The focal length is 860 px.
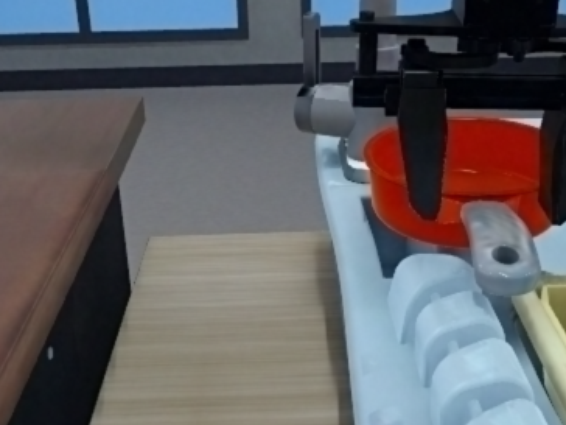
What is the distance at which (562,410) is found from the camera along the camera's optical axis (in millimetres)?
293

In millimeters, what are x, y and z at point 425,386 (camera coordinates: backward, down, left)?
(-263, 54, -44)

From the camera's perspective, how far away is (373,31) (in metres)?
0.28

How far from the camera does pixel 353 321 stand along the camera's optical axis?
1.003 feet

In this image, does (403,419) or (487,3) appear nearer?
(403,419)

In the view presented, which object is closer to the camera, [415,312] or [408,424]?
[408,424]

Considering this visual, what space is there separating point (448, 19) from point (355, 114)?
15.0cm

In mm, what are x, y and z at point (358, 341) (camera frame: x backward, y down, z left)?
(-291, 44, -26)

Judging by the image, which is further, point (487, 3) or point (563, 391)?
point (487, 3)

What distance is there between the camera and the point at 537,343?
0.915 feet

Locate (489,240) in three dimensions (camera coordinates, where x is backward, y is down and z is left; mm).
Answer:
(-282, 9, -68)

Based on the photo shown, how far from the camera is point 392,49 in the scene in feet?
1.41

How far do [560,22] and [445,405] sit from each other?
0.14 meters

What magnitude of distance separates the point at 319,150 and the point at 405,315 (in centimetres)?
22.1

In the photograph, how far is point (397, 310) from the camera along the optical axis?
299 mm

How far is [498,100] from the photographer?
0.951 ft

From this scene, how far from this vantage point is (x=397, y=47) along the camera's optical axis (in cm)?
43.1

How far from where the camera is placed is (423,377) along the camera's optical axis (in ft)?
0.86

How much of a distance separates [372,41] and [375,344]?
0.10m

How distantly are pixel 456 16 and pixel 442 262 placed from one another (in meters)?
0.09
